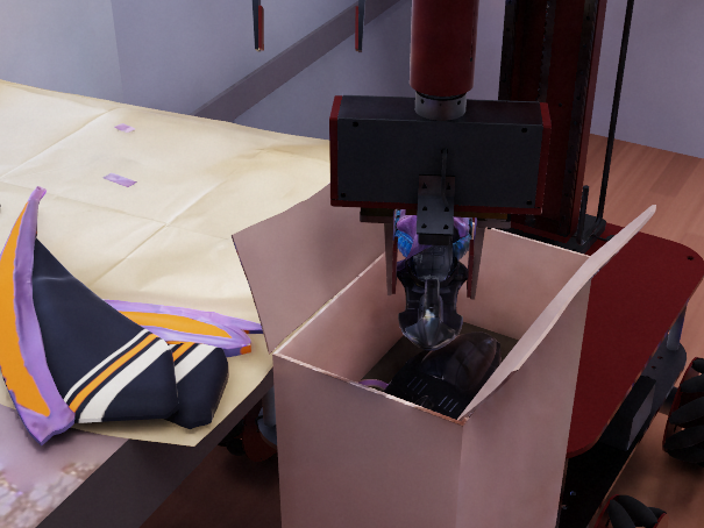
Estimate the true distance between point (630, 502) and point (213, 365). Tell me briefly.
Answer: Approximately 84.8 centimeters.
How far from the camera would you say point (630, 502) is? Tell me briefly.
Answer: Looks like 149.7 centimeters.
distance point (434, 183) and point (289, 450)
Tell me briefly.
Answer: Around 26.6 centimeters.
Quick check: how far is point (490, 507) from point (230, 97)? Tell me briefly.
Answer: 133.0 centimeters or so.
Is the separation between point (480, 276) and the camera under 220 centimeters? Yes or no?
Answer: Yes
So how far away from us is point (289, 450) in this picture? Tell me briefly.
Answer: Estimated at 90.1 centimeters.
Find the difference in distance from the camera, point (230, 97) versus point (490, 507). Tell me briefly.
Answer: Roughly 116.9 centimeters.
